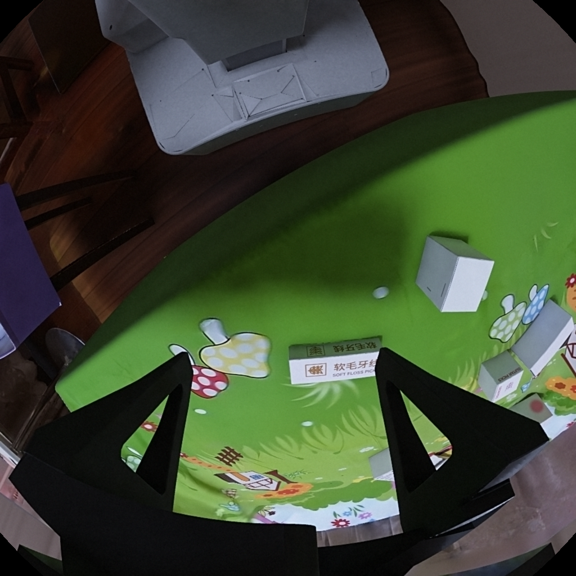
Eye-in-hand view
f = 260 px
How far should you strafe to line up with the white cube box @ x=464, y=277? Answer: right by 117 millimeters
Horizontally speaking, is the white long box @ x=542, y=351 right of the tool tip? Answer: yes
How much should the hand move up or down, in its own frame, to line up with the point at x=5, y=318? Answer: down by 53 millimeters
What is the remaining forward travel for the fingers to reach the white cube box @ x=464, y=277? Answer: 44 millimeters
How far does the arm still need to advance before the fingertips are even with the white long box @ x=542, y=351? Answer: 46 millimeters
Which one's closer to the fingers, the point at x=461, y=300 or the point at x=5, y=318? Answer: the point at x=461, y=300
